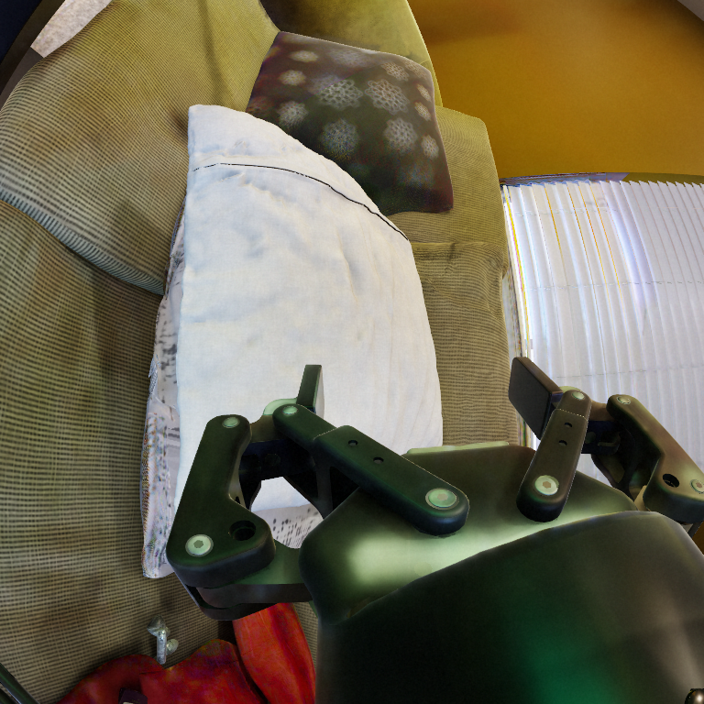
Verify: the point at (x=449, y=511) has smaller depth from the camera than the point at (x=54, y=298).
yes

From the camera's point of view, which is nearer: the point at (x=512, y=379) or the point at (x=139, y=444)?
point at (x=512, y=379)

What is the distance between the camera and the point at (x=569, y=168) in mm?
1055

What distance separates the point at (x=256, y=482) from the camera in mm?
113

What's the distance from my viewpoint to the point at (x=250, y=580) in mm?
64

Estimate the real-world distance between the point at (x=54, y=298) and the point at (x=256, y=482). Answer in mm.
333

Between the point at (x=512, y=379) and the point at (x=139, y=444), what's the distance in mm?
398

